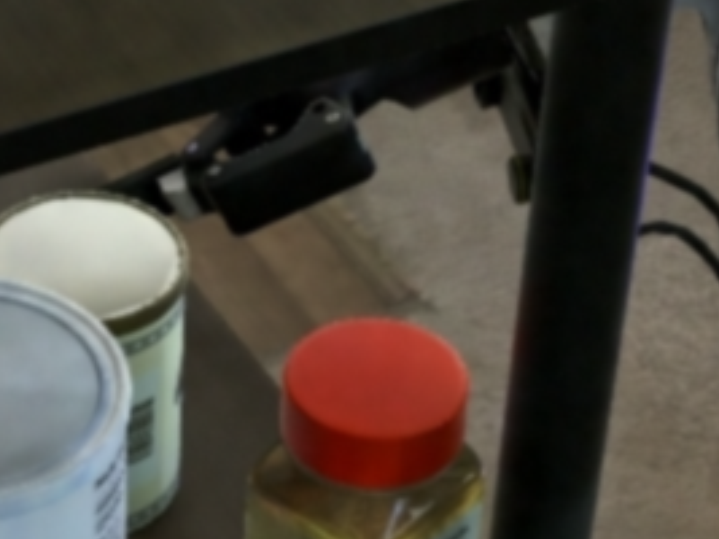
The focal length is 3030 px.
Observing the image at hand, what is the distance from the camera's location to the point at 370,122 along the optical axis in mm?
3018

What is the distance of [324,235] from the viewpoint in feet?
9.49

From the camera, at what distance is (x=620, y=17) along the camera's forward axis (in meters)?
0.75

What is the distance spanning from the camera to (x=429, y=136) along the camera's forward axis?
3.00m

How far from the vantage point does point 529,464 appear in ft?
2.79

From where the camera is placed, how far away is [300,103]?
1.13m

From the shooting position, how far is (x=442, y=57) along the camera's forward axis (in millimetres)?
1127

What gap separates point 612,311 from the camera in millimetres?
816

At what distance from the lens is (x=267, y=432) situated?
3.586 feet
